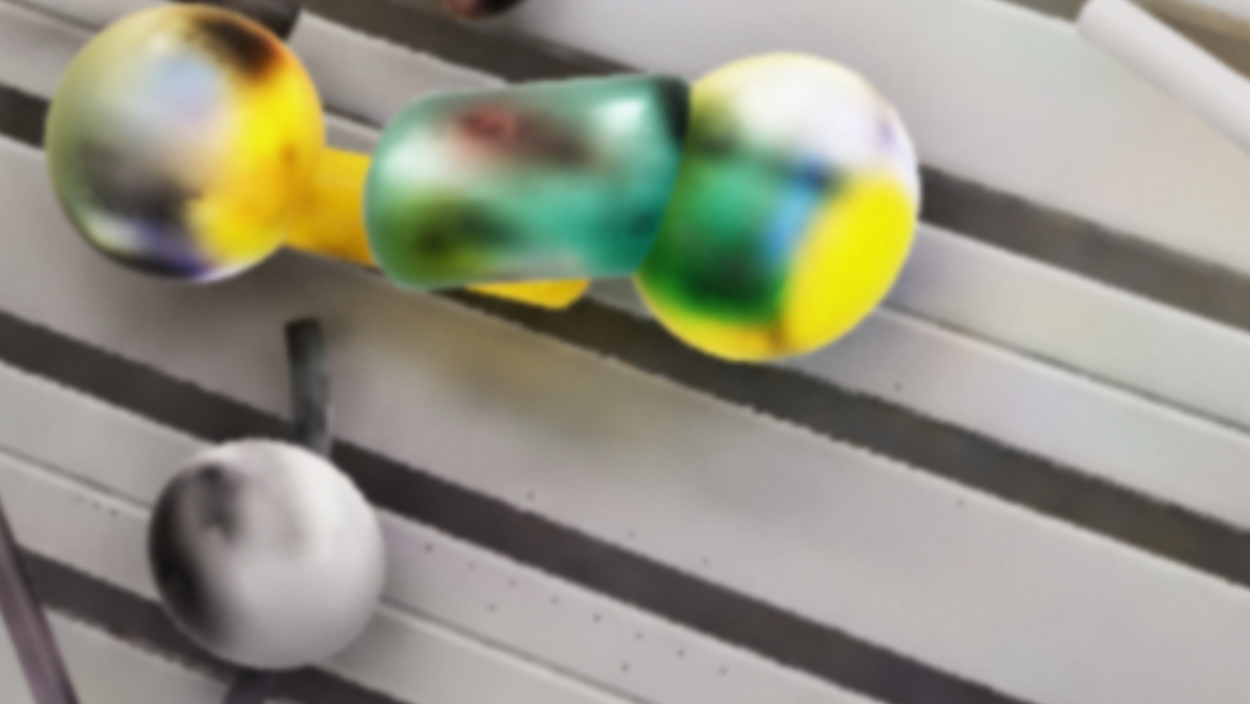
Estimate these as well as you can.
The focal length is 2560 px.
How wide should I open the fingers to get around the glossy grey knob located at column 229, row 520? In metres, please. Answer: 0.030 meters.
